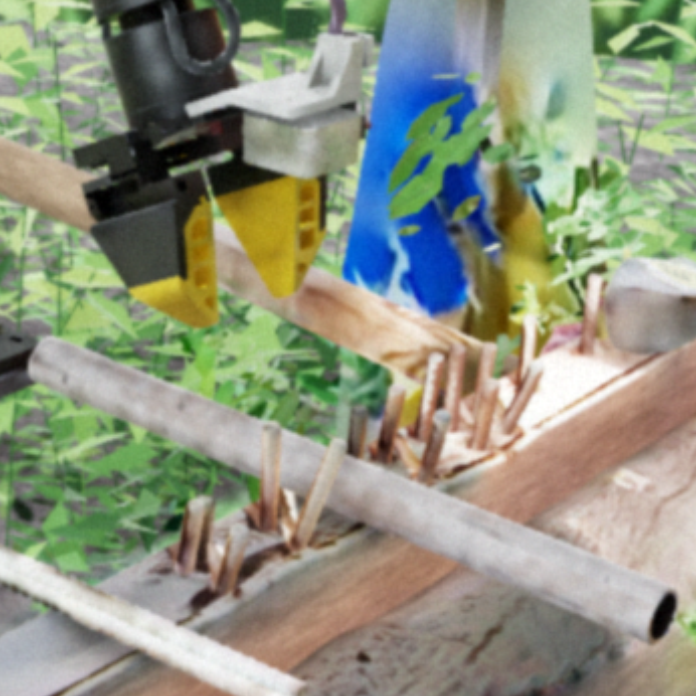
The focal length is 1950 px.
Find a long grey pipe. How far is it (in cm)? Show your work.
Location: (491, 542)
Endpoints: (492, 577), (514, 523)
Apparent size = sqrt((514 - 492)**2 + (577 - 523)**2) = 58 px
Real size ~ 2.6 cm
Depth = focal length * real size / apparent size = 1950 * 2.6 / 58 = 87.4 cm
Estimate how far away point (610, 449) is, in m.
1.12
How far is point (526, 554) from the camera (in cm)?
87.1
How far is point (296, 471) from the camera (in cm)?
94.4
